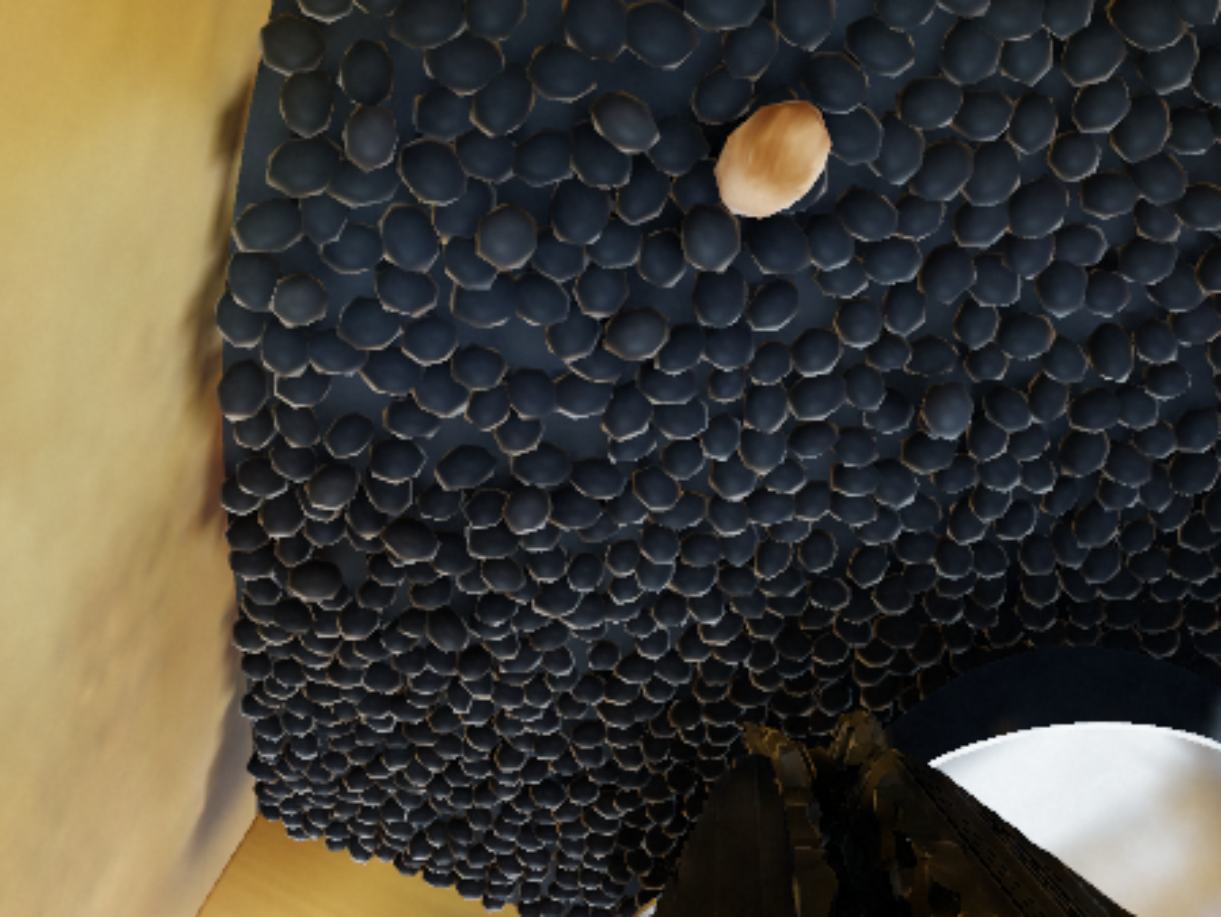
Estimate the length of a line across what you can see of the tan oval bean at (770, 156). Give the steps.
Real size ≈ 1.1 cm
Edges: (742, 125), (805, 194)
Size in the image = √((805 - 742)² + (194 - 125)²) = 93 px
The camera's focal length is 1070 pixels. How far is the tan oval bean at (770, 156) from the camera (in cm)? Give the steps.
Distance = focal length × real size / size in the image = 1070 × 1.1 / 93 = 12.7 cm
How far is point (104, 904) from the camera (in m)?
0.176
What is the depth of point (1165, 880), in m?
0.205
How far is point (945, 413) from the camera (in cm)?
15.3
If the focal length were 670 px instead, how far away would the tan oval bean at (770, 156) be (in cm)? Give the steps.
Distance = focal length × real size / size in the image = 670 × 1.1 / 93 = 7.9 cm
